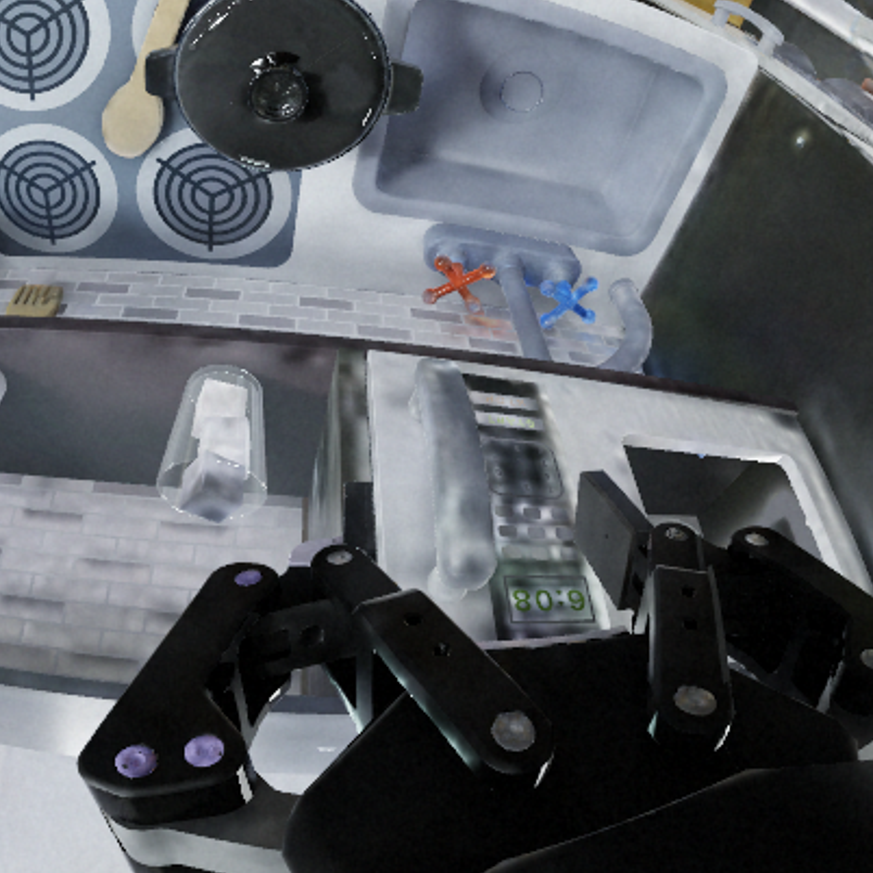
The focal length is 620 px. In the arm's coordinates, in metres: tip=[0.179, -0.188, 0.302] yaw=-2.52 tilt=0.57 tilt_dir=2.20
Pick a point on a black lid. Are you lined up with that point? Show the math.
Black lid: pixel (266, 38)
Spot straight below the gripper: (388, 85)
Gap right in the picture ≈ -0.069 m
Gap up in the picture ≈ 0.058 m
Picture right, in the arm's axes = (cos(yaw), sin(yaw)) = (cos(-2.52), sin(-2.52)) = (-0.813, -0.582)
Picture up, in the arm's axes = (-sin(yaw), cos(yaw)) = (0.582, -0.813)
Move = gap right × picture right + gap up × picture up = -0.069 × (-0.813, -0.582) + 0.058 × (0.582, -0.813) = (0.090, -0.007) m
New position = tip + move = (0.179, -0.188) + (0.090, -0.007) = (0.269, -0.195) m
Distance to move = √(0.090² + (-0.007)²) = 0.090 m
Lined up (within 0.02 m)? 0.090 ≥ 0.02, so no
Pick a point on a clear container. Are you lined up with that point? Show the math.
Clear container: pixel (237, 437)
Spot straight below the gripper: (388, 85)
Gap right in the picture ≈ -0.081 m
Gap up in the picture ≈ -0.053 m
Picture right, in the arm's axes = (cos(yaw), sin(yaw)) = (cos(-2.52), sin(-2.52)) = (-0.813, -0.582)
Picture up, in the arm's axes = (-sin(yaw), cos(yaw)) = (0.582, -0.813)
Move = gap right × picture right + gap up × picture up = -0.081 × (-0.813, -0.582) + (-0.053) × (0.582, -0.813) = (0.035, 0.090) m
New position = tip + move = (0.179, -0.188) + (0.035, 0.090) = (0.214, -0.098) m
Distance to move = √(0.035² + 0.090²) = 0.097 m
Lined up (within 0.02 m)? 0.097 ≥ 0.02, so no
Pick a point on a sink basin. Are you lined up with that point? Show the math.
Sink basin: pixel (596, 124)
Spot straight below the gripper: (388, 85)
Gap right in the picture ≈ 0.180 m
Gap up in the picture ≈ -0.054 m
Picture right, in the arm's axes = (cos(yaw), sin(yaw)) = (cos(-2.52), sin(-2.52)) = (-0.813, -0.582)
Picture up, in the arm's axes = (-sin(yaw), cos(yaw)) = (0.582, -0.813)
Move = gap right × picture right + gap up × picture up = 0.180 × (-0.813, -0.582) + (-0.054) × (0.582, -0.813) = (-0.178, -0.061) m
New position = tip + move = (0.179, -0.188) + (-0.178, -0.061) = (0.001, -0.249) m
Distance to move = √((-0.178)² + (-0.061)²) = 0.188 m
Lined up (within 0.02 m)? 0.188 ≥ 0.02, so no
